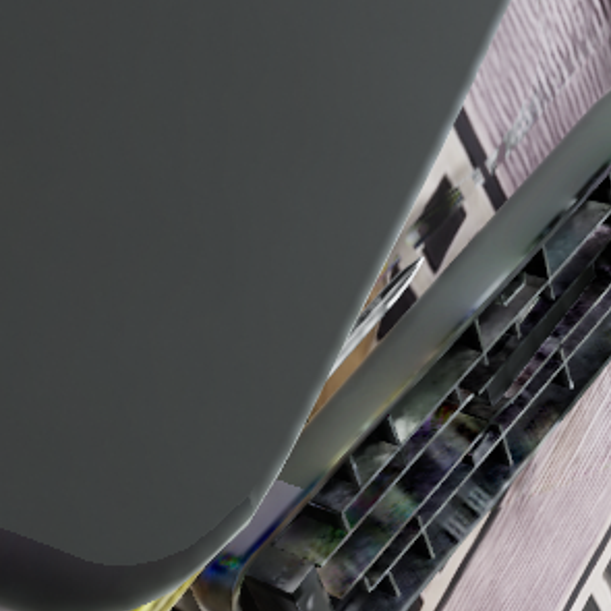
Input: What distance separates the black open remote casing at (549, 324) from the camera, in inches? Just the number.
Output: 12.5
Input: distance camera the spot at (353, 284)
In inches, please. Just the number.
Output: 8.3
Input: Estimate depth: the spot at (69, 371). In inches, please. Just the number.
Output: 6.7
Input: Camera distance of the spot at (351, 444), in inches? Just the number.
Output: 10.5
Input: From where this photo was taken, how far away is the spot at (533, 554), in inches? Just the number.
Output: 14.9
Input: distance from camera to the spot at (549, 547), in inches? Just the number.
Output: 15.1
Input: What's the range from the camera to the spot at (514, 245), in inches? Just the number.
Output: 11.7
